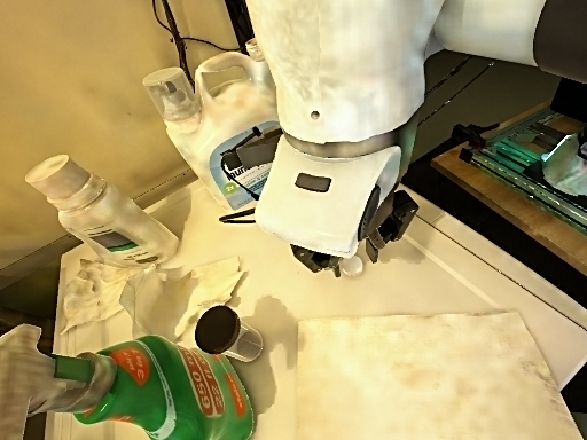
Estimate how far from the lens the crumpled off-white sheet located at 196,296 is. Around 40.1 cm.
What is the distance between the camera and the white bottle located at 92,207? Around 34.3 cm.
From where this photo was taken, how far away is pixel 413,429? Estimated at 24.8 cm.
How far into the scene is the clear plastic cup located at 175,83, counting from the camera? It's 33.5 cm away.
